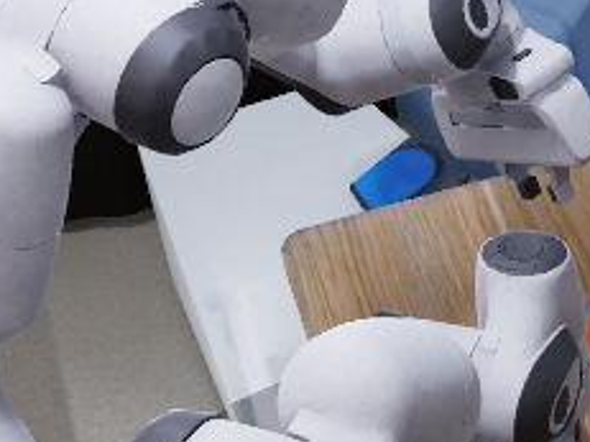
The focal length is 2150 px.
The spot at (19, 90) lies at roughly 1.45m from the camera.
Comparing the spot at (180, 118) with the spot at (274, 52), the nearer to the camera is the spot at (180, 118).
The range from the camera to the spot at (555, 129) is 1.86m.
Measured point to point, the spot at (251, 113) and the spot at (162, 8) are 1.81m apart.
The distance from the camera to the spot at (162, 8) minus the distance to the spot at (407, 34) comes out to -0.32m.
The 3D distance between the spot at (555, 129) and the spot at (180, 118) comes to 0.50m.
